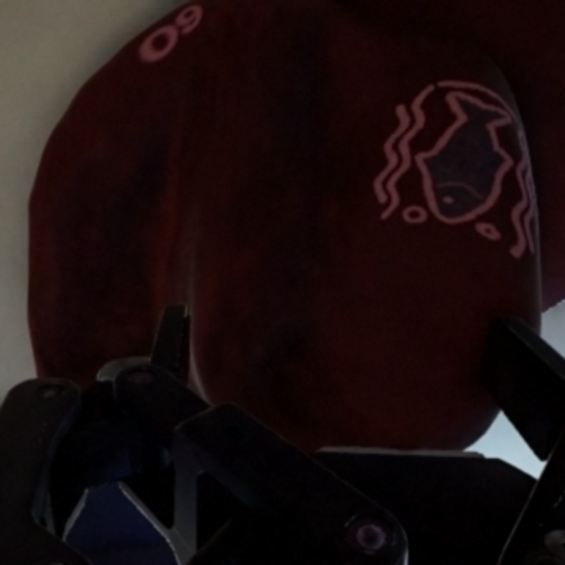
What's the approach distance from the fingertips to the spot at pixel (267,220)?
1.1 cm.
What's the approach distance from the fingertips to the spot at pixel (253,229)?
1.0 cm.
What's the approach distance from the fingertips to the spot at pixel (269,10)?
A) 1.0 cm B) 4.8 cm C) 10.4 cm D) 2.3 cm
B) 4.8 cm
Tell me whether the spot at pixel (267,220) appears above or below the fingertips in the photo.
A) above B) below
A) above
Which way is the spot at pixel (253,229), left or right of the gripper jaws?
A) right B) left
B) left
